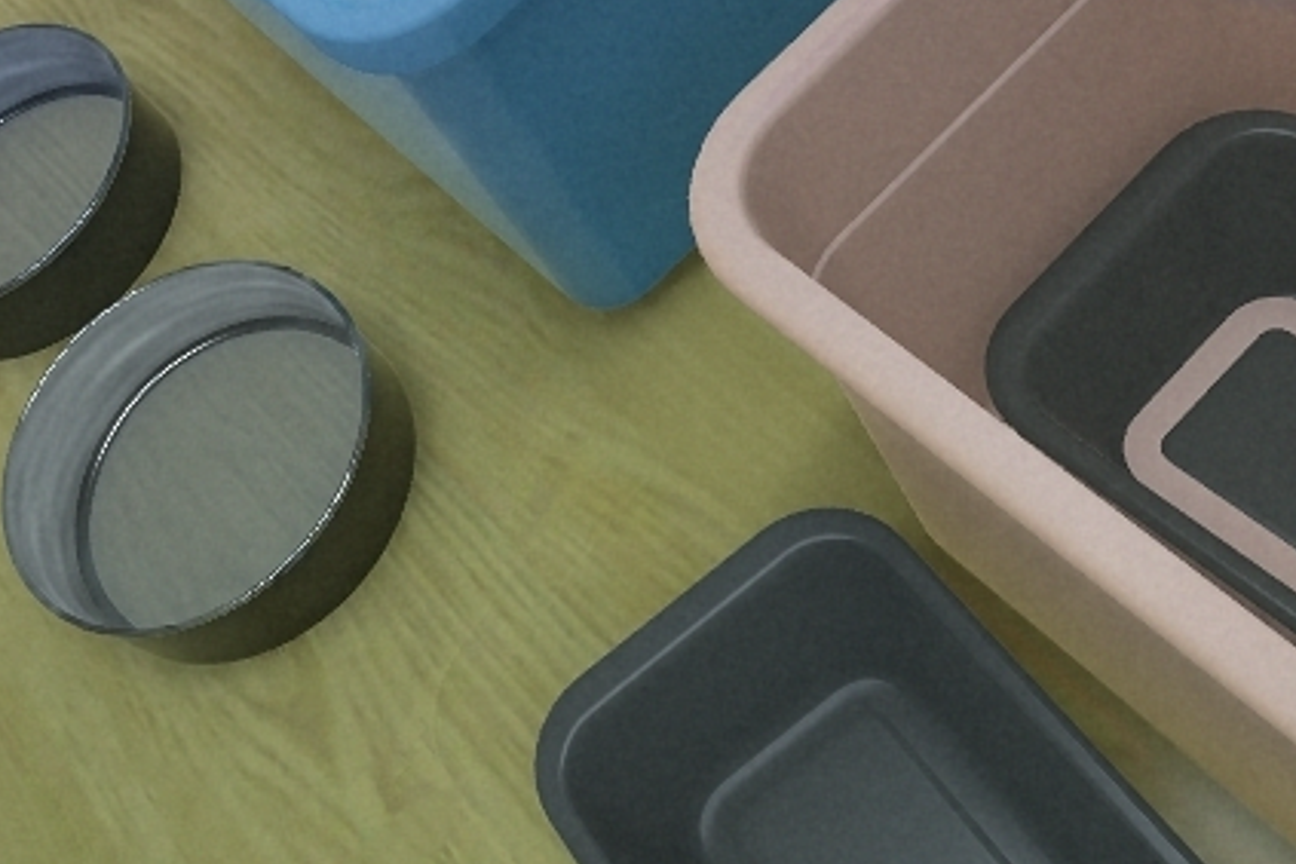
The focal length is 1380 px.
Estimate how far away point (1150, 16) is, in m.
0.375
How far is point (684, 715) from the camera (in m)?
0.410
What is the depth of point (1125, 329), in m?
0.417
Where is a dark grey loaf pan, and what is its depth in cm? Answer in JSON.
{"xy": [1089, 329], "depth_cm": 40.8}
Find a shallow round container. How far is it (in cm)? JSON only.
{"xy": [157, 510], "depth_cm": 52.8}
